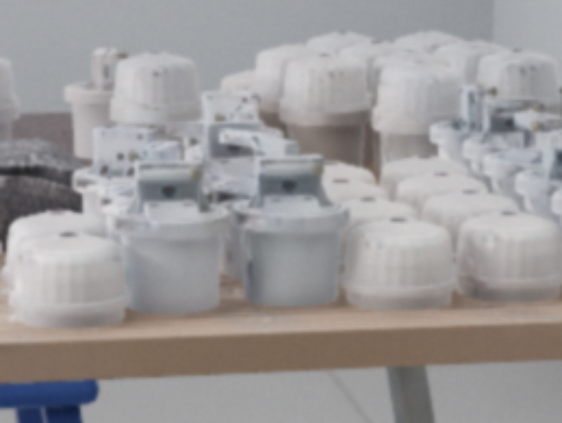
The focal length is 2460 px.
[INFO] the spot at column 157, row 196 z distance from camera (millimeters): 1011
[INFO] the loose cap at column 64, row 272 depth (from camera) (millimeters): 968
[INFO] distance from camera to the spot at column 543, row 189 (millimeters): 1079
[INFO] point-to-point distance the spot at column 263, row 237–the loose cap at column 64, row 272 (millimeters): 88
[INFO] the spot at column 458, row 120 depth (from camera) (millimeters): 1249
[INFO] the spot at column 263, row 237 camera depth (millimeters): 1005
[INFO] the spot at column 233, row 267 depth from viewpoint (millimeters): 1065
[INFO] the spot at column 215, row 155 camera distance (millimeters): 1122
